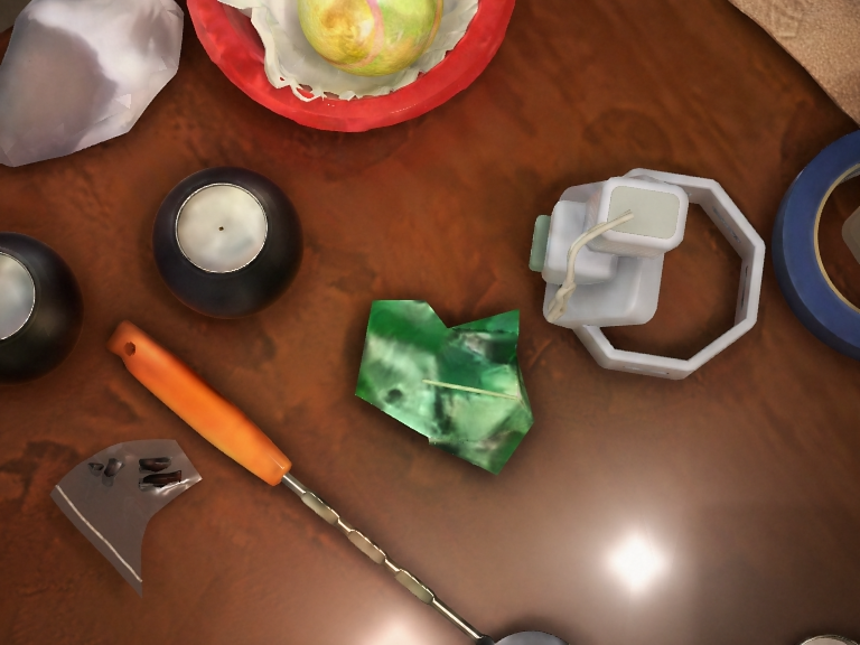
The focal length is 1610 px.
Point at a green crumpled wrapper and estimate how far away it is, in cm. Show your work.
Location: (470, 364)
Endpoints: (358, 377), (527, 393)
Size in the image = √((527 - 358)² + (393 - 377)²) = 170 px
Real size ≈ 7.5 cm
Distance from the camera = focal length × real size / size in the image = 1610 × 7.5 / 170 = 71.0 cm
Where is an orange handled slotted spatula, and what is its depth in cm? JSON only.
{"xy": [196, 404], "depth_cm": 71.4}
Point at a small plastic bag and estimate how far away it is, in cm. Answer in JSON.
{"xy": [114, 507], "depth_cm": 70.2}
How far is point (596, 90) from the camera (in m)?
0.757
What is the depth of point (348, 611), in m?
0.713
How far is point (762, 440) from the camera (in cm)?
72.9
